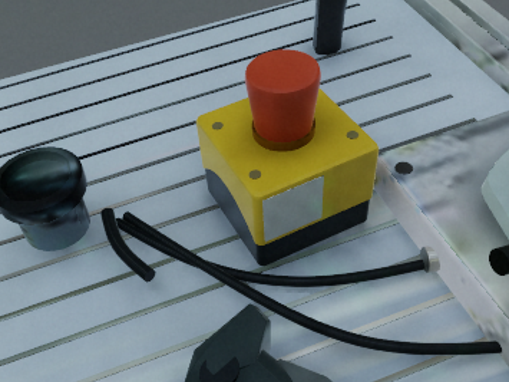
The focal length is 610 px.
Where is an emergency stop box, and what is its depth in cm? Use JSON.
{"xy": [270, 158], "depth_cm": 31.2}
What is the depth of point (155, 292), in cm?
33.6
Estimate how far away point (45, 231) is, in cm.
34.3
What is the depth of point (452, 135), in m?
0.351
